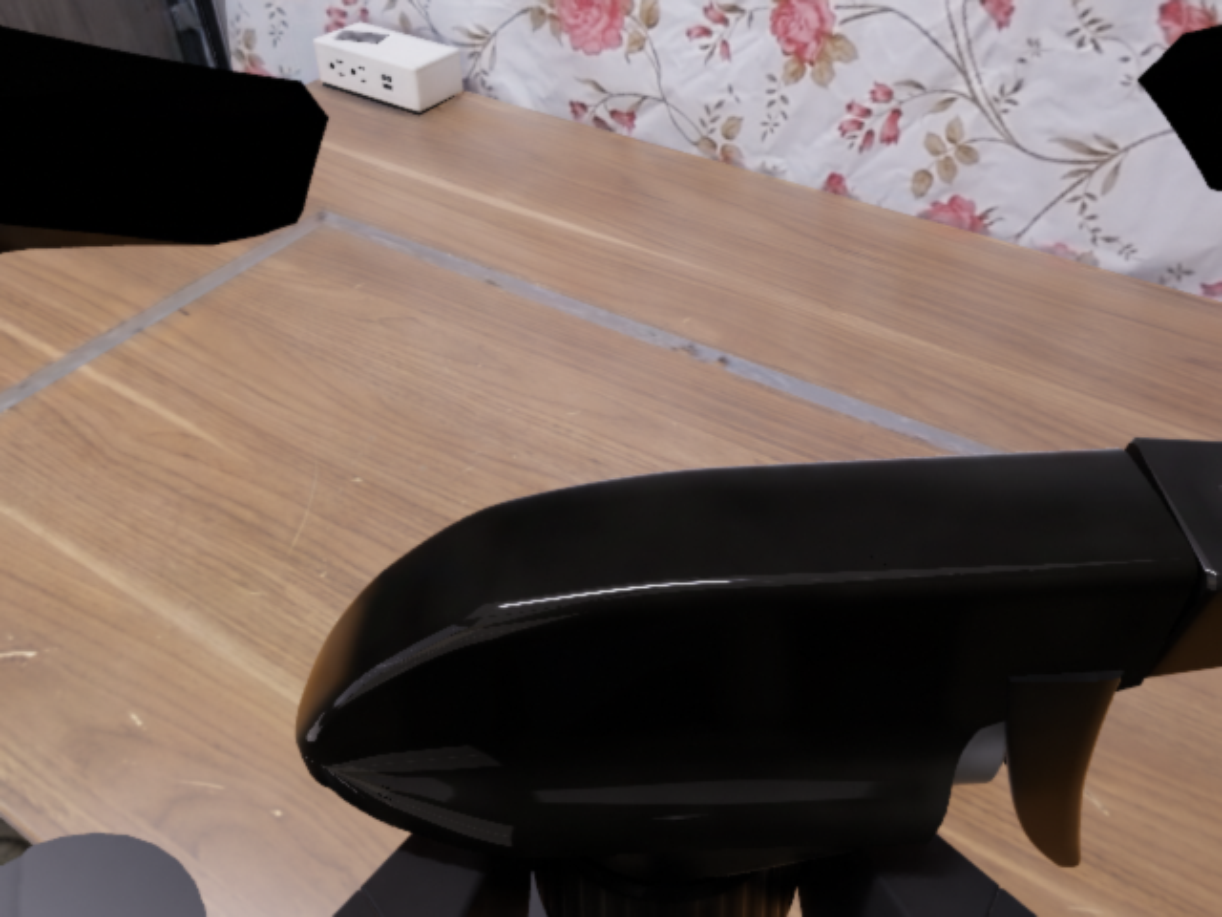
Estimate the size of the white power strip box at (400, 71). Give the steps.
Real size ~ 15.6 cm
Opposite edges: (315, 48), (461, 88)
Size in the image = sqrt((461 - 315)**2 + (88 - 48)**2) = 151 px
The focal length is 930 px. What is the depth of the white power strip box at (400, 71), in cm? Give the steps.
Depth = focal length * real size / size in the image = 930 * 15.6 / 151 = 96.1 cm
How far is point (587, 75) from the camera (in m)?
0.91
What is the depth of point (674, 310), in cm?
70.2
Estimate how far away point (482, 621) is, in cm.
7.4
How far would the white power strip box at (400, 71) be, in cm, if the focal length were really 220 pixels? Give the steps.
Depth = focal length * real size / size in the image = 220 * 15.6 / 151 = 22.7 cm
